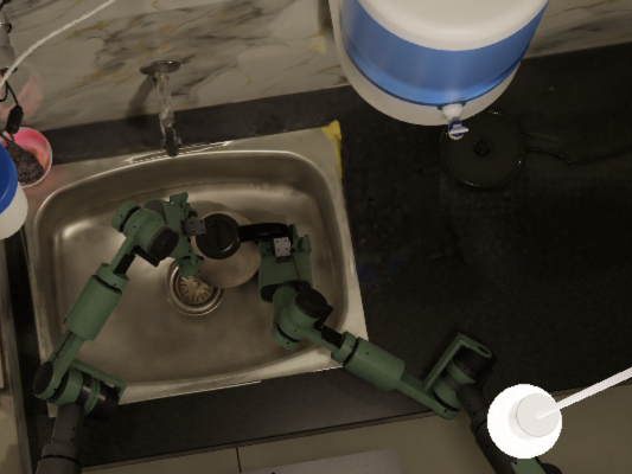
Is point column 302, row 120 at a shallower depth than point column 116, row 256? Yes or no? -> No.
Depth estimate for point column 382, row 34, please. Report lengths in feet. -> 7.7 feet.
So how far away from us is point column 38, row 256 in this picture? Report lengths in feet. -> 10.8 feet.
